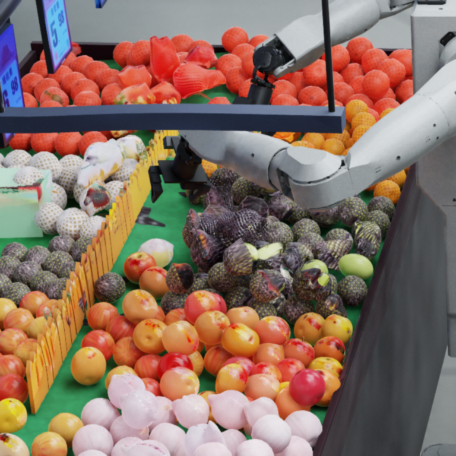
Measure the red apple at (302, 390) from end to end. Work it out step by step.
Actual size ≈ 7.8 cm
Endpoints: (293, 400), (320, 374)
Apparent size = √((320 - 293)² + (400 - 374)²) = 37 px
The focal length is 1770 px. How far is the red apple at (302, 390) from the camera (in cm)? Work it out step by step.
Depth = focal length × actual size / apparent size = 1770 × 7.8 / 37 = 373.1 cm
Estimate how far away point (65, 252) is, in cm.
430.8
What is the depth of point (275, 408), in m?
3.623
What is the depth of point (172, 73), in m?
5.176
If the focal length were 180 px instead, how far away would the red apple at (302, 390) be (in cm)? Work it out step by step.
Depth = focal length × actual size / apparent size = 180 × 7.8 / 37 = 37.9 cm
